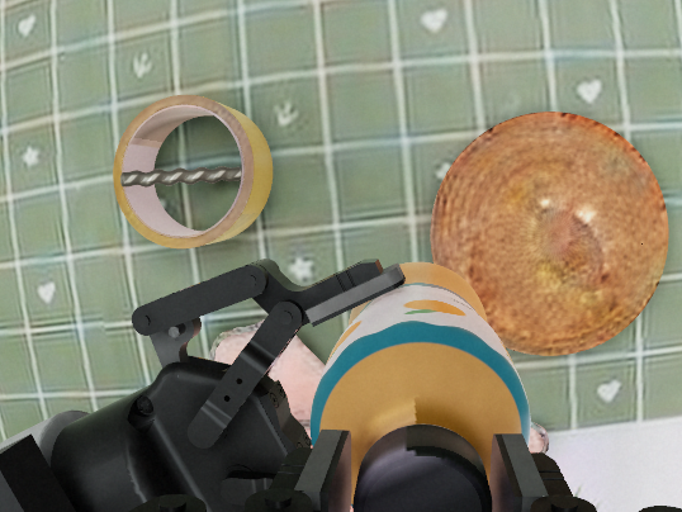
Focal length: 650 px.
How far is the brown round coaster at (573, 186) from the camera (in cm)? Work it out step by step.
Physical size ≈ 15.5 cm
Edge pixels: (476, 137), (632, 321)
Apparent size = √((632 - 476)² + (321 - 137)²) = 241 px
Distance = focal length × physical size / apparent size = 650 × 15.5 / 241 = 41.8 cm
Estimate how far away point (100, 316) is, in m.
0.419
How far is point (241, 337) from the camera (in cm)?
41.4
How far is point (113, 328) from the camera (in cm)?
42.0
